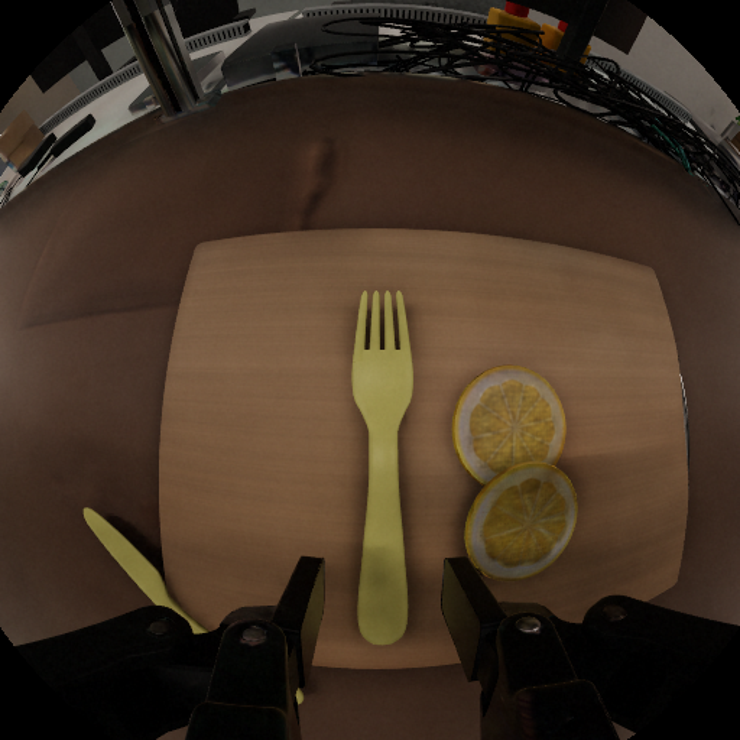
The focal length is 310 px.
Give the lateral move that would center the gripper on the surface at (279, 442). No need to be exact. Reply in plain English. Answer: Roughly 5 centimeters to the left for the surface at (279, 442).
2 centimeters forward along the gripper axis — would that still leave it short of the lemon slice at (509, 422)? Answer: yes
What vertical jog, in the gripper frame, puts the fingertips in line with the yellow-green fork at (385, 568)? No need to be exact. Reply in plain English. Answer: The TCP, moving up or down in the gripper frame to center on the yellow-green fork at (385, 568), needs to go 1 centimeter down.
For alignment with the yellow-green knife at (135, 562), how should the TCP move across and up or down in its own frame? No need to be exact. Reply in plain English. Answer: In the gripper's frame, pointing the fingers straight at the yellow-green knife at (135, 562) calls for a shift of 14 centimeters to the left and 3 centimeters down.
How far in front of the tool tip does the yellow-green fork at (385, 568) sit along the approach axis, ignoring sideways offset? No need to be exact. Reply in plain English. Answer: 3 centimeters along the approach axis.
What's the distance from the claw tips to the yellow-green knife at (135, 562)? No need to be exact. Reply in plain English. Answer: I'd put it at 14 centimeters.
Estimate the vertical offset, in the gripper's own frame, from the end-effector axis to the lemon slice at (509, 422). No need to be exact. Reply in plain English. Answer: It's 5 centimeters up.
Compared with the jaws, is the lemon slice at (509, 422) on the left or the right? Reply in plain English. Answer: Right, as far as I can tell.
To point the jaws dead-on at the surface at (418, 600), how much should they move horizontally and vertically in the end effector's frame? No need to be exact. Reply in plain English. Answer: Jog 2 centimeters to the right and 3 centimeters down.
